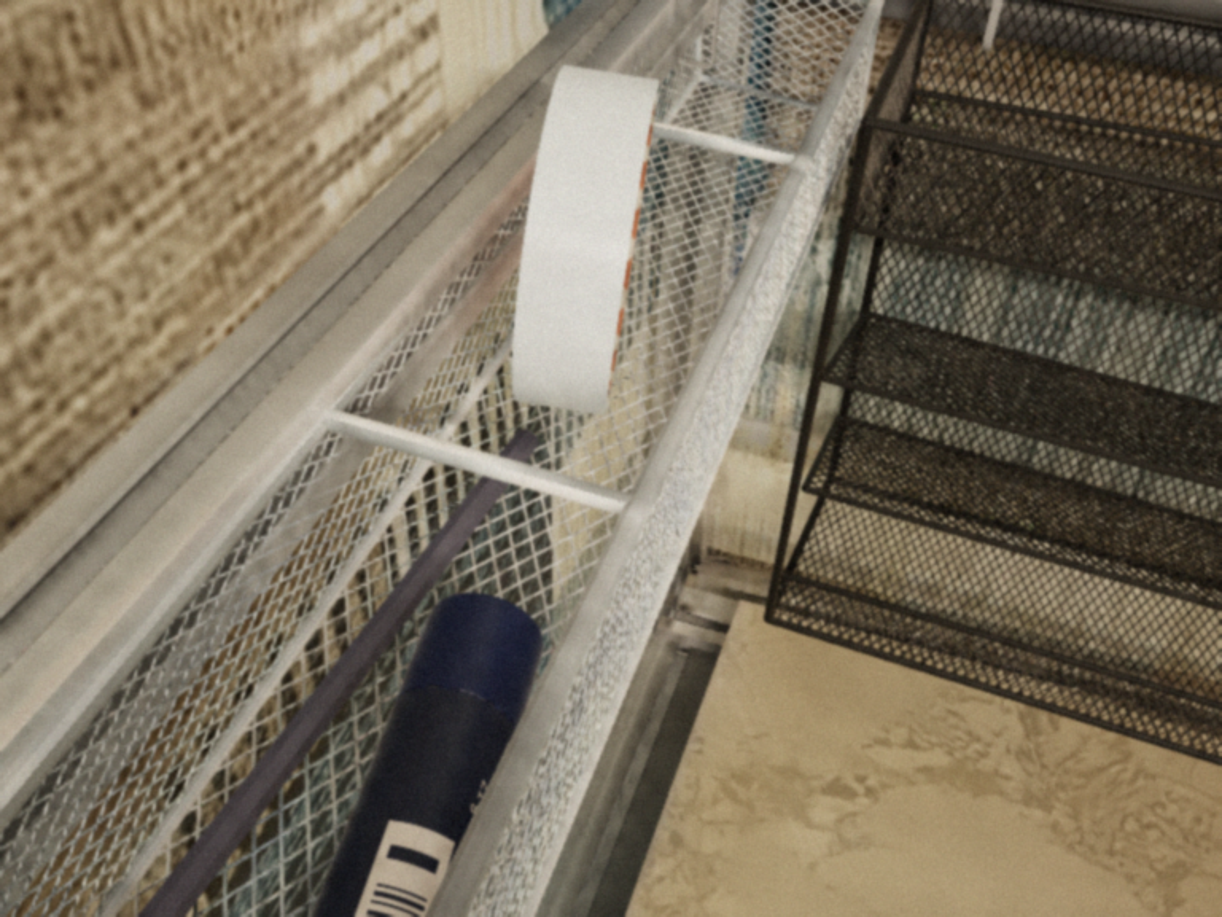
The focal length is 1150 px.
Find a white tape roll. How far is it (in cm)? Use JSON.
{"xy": [570, 167], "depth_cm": 25.8}
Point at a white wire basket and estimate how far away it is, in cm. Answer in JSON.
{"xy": [785, 231], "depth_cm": 34.6}
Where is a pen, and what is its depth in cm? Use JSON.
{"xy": [198, 874], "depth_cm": 20.5}
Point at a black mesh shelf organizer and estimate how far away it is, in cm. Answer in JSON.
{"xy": [879, 120], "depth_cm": 37.8}
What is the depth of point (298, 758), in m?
0.23
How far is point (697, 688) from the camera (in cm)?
72.3
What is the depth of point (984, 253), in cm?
41.1
